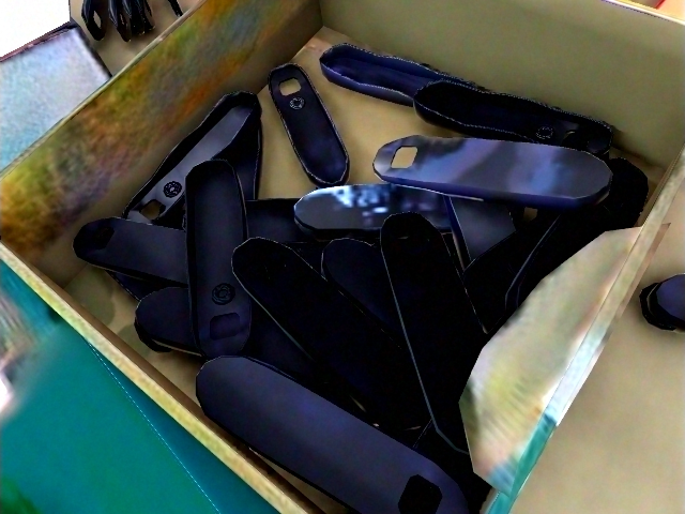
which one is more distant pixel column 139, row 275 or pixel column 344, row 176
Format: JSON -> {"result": "pixel column 344, row 176"}
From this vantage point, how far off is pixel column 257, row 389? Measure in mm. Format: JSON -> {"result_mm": 176}
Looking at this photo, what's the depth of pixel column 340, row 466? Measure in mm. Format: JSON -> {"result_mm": 163}
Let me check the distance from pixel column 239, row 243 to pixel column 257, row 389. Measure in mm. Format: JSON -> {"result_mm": 79}
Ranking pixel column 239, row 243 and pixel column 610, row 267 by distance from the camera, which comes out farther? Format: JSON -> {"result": "pixel column 239, row 243"}
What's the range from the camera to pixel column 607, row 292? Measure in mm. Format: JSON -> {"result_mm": 160}
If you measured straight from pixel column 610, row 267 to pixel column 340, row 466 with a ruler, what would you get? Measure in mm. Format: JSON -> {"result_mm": 111}
